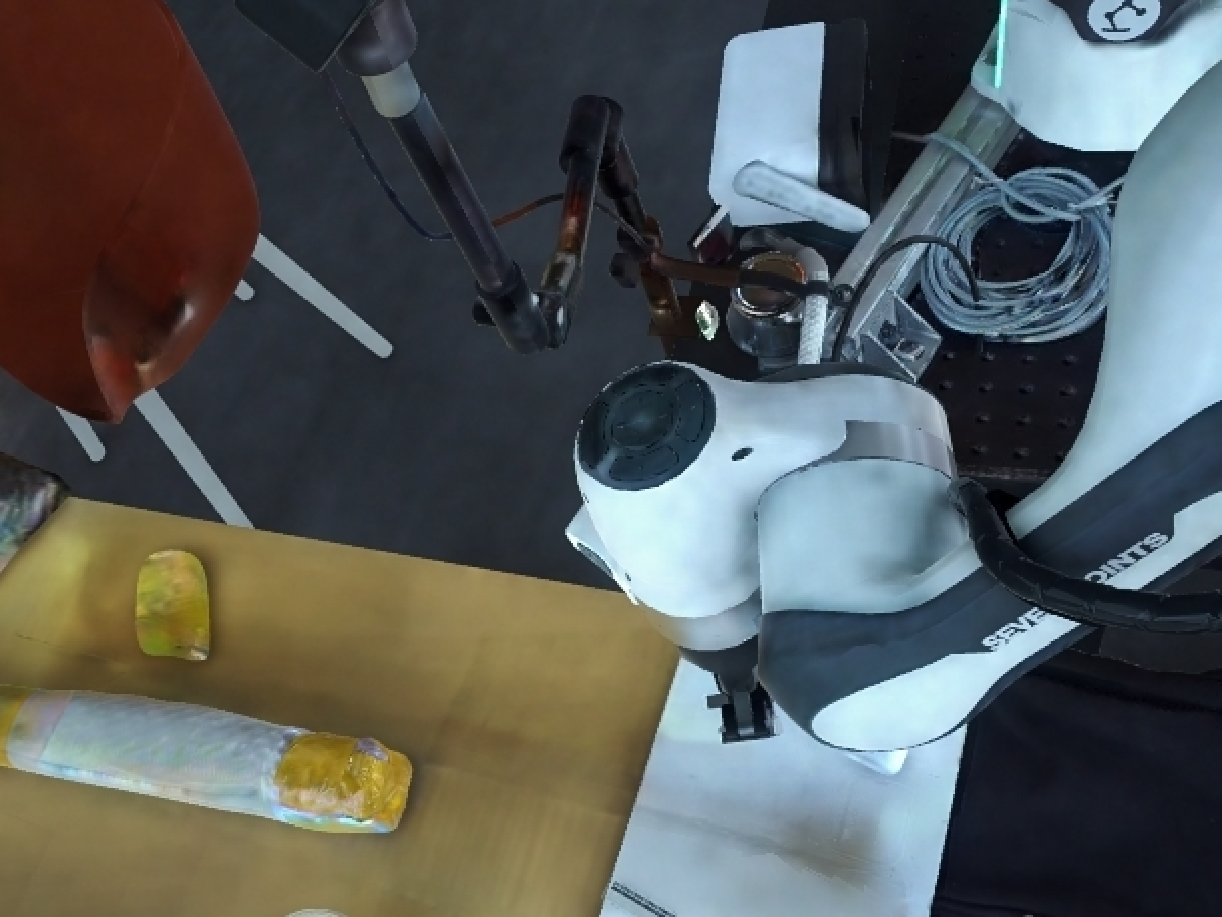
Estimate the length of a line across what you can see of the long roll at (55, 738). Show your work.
Real size ≈ 7.1 cm
Endpoints: (48, 776), (65, 690)
Size in the image = √((65 - 48)² + (776 - 690)²) = 88 px
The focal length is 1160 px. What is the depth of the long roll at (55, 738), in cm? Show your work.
Distance = focal length · real size / size in the image = 1160 · 7.1 / 88 = 93.6 cm
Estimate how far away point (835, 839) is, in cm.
76.4
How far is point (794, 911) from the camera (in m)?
0.749
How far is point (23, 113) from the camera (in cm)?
195.6
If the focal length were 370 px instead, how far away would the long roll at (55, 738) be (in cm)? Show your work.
Distance = focal length · real size / size in the image = 370 · 7.1 / 88 = 29.9 cm
